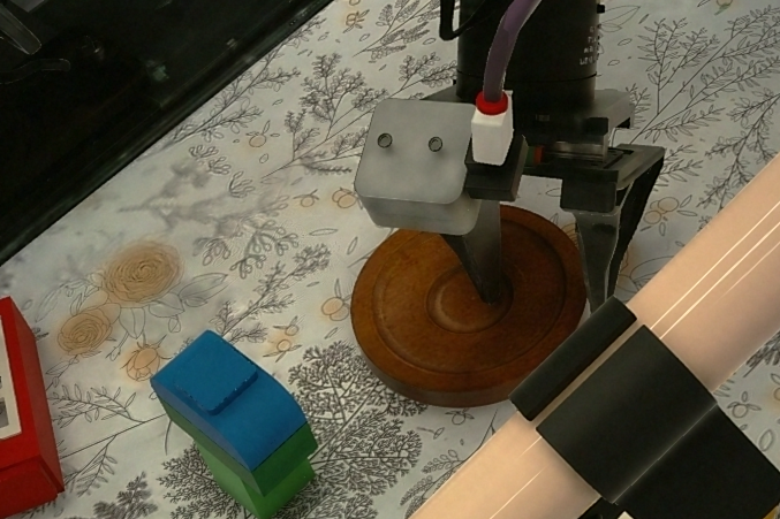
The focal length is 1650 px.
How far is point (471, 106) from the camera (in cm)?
59.6
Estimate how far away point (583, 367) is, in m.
0.432
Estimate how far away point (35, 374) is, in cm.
77.2
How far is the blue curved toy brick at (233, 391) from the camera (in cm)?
68.3
